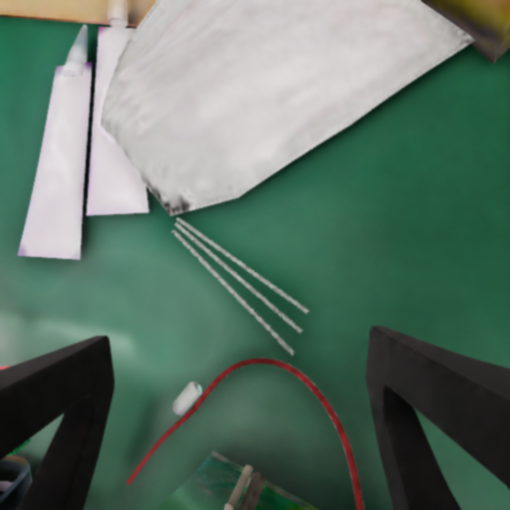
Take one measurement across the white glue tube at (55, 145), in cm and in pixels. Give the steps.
True size ≈ 11.1 cm
Edges: (49, 257), (60, 65)
Apparent size = √((60 - 49)² + (257 - 65)²) = 192 px
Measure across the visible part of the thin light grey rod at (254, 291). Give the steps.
True size ≈ 8.7 cm
Edges: (175, 223), (301, 332)
Apparent size = √((301 - 175)² + (332 - 223)²) = 167 px
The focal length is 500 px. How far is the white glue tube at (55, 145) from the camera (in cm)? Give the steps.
Distance from the camera = focal length · true size / apparent size = 500 · 11.1 / 192 = 28.9 cm
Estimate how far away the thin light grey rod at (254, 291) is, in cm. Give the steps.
Distance from the camera = focal length · true size / apparent size = 500 · 8.7 / 167 = 26.0 cm
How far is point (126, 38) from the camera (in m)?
0.28
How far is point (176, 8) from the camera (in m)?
0.28
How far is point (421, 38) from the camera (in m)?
0.25
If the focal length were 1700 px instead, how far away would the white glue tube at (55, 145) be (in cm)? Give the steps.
Distance from the camera = focal length · true size / apparent size = 1700 · 11.1 / 192 = 98.3 cm
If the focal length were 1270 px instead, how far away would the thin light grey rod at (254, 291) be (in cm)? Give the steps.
Distance from the camera = focal length · true size / apparent size = 1270 · 8.7 / 167 = 66.2 cm
